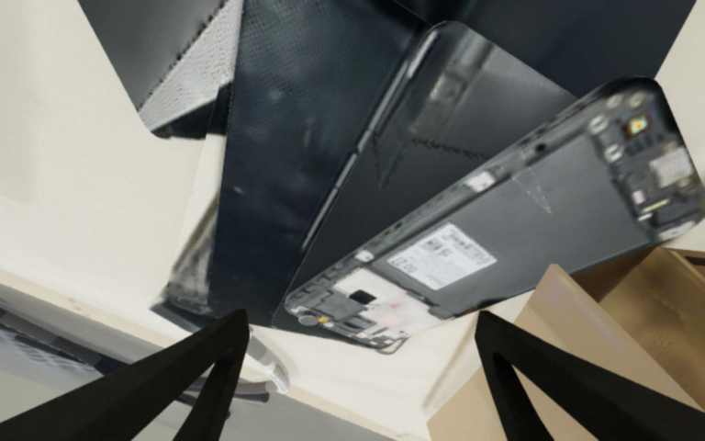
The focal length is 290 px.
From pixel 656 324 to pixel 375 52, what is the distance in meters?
0.138

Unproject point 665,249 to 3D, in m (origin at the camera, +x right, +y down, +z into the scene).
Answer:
(0.119, 0.011, 0.111)

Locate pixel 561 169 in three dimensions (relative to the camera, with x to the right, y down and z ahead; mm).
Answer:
(60, -15, 84)

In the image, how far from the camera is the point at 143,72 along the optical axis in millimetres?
90

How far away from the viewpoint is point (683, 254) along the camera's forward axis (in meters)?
0.108

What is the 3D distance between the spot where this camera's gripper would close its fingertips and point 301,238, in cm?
4.1

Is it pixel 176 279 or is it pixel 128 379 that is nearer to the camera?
pixel 128 379

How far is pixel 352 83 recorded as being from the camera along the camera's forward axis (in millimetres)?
77

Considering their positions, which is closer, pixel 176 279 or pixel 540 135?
pixel 540 135

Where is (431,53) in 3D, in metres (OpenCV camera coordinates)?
(0.019, -0.039, 0.068)

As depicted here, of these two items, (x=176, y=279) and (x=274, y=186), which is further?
(x=176, y=279)

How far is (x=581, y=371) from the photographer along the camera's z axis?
2.61 inches

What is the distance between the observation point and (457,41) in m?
0.066

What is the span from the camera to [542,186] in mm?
88

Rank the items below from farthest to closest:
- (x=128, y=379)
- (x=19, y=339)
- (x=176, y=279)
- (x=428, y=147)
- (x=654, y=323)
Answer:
(x=19, y=339) > (x=176, y=279) > (x=654, y=323) > (x=428, y=147) > (x=128, y=379)

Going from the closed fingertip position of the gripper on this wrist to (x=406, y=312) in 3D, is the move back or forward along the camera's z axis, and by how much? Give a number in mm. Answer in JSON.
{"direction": "forward", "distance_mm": 27}

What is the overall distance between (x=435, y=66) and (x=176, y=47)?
0.074 metres

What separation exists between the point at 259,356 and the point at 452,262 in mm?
153

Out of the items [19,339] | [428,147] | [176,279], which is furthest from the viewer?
[19,339]

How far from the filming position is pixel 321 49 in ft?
0.235

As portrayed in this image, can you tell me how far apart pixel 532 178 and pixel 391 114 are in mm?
47

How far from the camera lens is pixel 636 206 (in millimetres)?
93

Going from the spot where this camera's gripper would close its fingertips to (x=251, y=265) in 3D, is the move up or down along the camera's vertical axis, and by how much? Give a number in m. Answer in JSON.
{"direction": "up", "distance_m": 0.019}

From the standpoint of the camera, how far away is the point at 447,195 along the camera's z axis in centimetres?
9.2

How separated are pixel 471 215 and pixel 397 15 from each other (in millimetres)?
62

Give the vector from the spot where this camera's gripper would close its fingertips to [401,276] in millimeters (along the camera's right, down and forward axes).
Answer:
(17, -17, 8)

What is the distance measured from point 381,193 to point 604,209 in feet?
0.237
